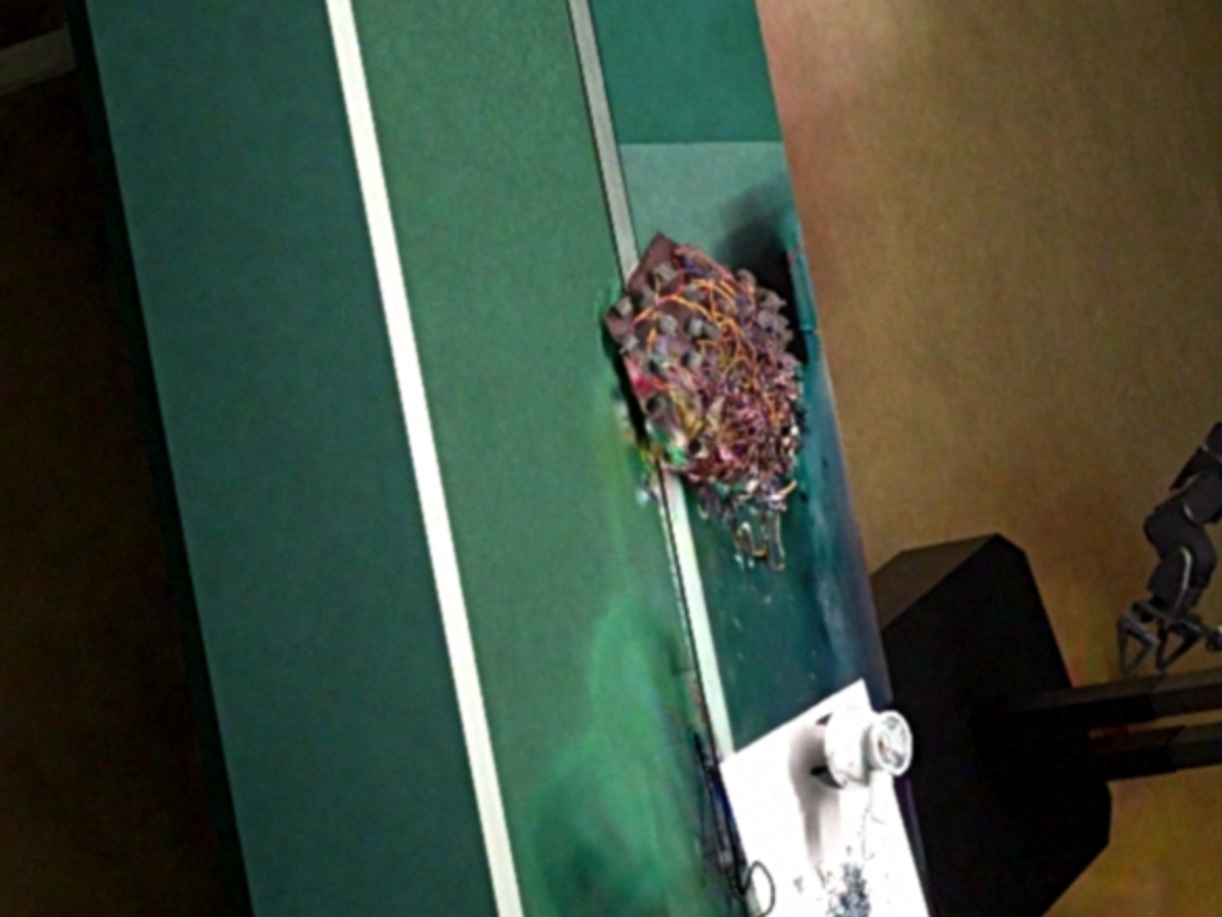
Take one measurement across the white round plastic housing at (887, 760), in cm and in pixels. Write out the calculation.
Physical span ≈ 14.5 cm
Opposite edges: (887, 712), (887, 824)
Span in pixels = 824 - 712 = 112 px
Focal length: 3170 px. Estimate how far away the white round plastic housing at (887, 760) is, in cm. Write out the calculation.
Distance from the camera = focal length · physical span / span in pixels = 3170 · 14.5 / 112 = 410.4 cm
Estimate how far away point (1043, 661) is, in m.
5.58
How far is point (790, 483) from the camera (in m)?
4.22
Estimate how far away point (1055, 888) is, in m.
5.46
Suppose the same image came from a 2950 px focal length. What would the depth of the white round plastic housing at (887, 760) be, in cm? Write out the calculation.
Distance from the camera = focal length · physical span / span in pixels = 2950 · 14.5 / 112 = 381.9 cm
